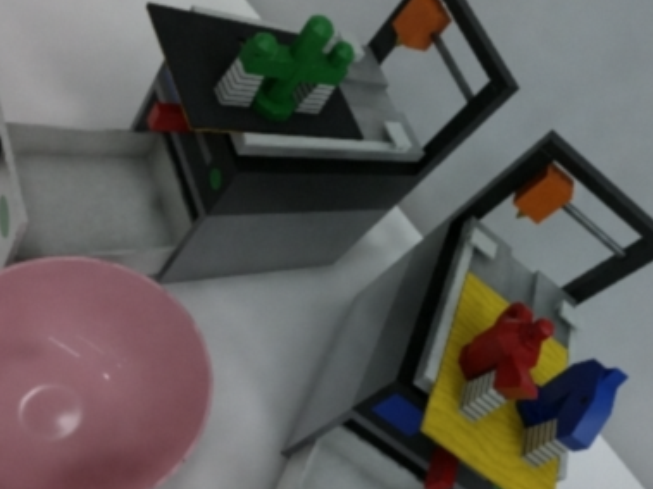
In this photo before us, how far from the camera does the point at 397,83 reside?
0.677 metres

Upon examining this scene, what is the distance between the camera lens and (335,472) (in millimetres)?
476

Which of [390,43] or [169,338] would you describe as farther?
[390,43]

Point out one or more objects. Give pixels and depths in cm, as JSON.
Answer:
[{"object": "cactus", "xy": [316, 33], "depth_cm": 35.2}, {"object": "machine", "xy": [385, 348], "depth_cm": 42.1}, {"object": "pink bowl", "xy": [71, 412], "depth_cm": 41.0}, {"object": "plate", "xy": [180, 42], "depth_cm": 38.8}, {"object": "support", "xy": [476, 400], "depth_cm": 33.8}, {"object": "teapot", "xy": [510, 340], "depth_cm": 33.9}]

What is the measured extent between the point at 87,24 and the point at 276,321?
1.088ft

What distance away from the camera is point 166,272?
479 millimetres

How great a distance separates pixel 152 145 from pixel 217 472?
0.862ft

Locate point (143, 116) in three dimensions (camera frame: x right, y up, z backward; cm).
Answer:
(-14.0, 10.0, -49.7)

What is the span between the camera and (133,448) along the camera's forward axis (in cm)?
40.5

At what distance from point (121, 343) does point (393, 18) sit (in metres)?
0.320

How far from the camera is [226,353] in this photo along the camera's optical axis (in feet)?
1.624

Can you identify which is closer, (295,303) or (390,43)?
(390,43)

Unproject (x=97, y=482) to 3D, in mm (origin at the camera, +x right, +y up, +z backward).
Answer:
(-134, -141, -385)

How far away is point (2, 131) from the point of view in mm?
386

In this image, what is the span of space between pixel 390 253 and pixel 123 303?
309 mm

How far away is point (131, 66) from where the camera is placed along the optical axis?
0.604 m

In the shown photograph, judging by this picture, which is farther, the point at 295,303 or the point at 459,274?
the point at 295,303

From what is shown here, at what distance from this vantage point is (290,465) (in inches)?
17.96
